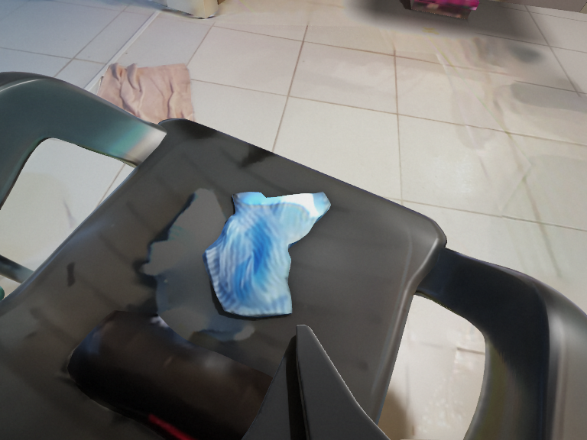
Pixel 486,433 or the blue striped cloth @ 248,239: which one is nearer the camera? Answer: Pixel 486,433
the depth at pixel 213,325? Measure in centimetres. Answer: 33.7 centimetres
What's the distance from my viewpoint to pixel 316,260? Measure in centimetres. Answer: 37.3 centimetres
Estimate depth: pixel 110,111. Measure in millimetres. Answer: 386 millimetres
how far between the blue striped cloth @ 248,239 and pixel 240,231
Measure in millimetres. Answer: 13 millimetres
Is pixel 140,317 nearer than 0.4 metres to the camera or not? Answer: Yes
